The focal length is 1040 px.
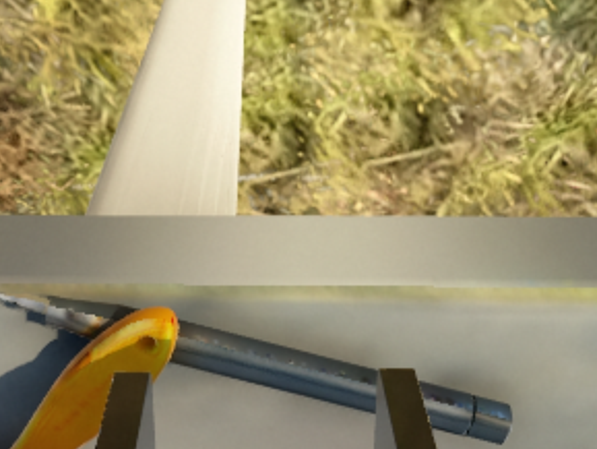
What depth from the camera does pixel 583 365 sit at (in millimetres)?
289

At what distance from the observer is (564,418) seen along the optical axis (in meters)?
0.299

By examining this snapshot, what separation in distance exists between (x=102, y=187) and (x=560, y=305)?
24.4 centimetres

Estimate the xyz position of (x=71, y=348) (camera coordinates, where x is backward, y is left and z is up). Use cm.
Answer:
(-29.4, 6.5, -3.5)

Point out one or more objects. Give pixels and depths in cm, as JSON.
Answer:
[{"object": "dark grey rod", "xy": [281, 373], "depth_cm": 28.1}]

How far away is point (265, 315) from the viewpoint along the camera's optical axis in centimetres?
28.5

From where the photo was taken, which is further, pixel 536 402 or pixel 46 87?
pixel 46 87

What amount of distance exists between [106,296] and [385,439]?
0.123 meters

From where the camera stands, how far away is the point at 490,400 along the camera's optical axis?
0.957 ft

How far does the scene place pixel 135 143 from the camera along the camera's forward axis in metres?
0.491

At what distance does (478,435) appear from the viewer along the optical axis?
28.9 cm

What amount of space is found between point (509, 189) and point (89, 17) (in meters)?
0.448

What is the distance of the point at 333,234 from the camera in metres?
0.303

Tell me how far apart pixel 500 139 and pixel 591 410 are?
29.90 inches

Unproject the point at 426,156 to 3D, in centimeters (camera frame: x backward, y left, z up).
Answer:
(-104.7, -12.7, 6.8)

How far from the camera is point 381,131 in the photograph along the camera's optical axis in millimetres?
1034

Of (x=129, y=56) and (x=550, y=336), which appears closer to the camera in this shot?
(x=550, y=336)
